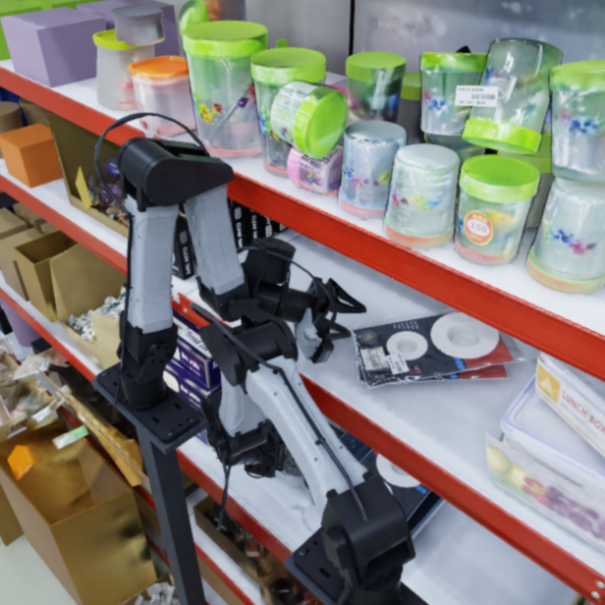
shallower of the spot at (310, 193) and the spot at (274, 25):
The spot at (310, 193).
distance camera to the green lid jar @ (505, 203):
659 millimeters.
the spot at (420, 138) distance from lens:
1002 millimeters.
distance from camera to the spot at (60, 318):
1635 millimeters.
